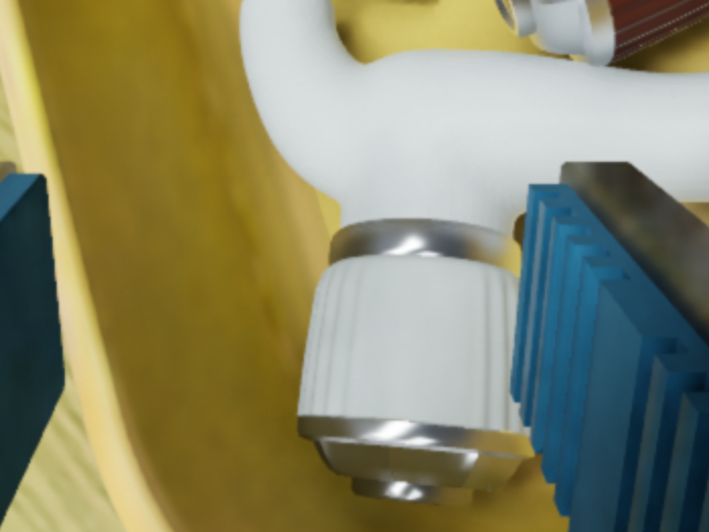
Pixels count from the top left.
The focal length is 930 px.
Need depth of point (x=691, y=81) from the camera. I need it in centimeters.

About 13.6 cm.

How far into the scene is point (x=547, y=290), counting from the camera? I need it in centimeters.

Maybe 7.5 cm.

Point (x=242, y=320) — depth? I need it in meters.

Looks like 0.154 m.

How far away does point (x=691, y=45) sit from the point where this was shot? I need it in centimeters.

Looks like 15.5 cm.

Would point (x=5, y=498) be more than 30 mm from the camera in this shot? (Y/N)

Y

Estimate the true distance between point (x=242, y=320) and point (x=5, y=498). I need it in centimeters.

About 8.6 cm apart.

